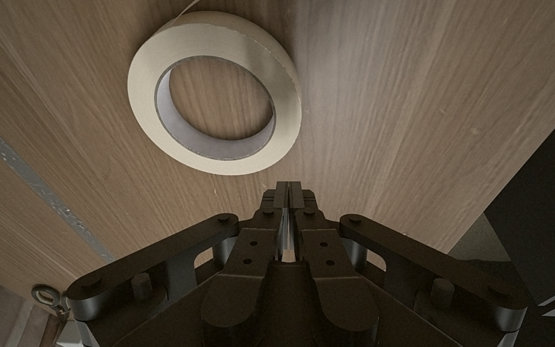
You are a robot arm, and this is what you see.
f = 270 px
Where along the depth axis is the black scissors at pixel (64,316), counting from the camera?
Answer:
61.0 centimeters.
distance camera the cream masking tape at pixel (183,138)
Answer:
21.0 centimeters.
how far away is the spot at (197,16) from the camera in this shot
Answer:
15.5 centimeters.
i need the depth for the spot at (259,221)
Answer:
11.0 centimeters.
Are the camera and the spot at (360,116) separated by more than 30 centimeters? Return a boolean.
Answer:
False
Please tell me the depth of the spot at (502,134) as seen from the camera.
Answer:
21.2 centimeters.
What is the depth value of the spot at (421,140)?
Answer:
22.1 centimeters.
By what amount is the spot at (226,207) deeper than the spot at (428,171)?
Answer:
5.5 centimeters.
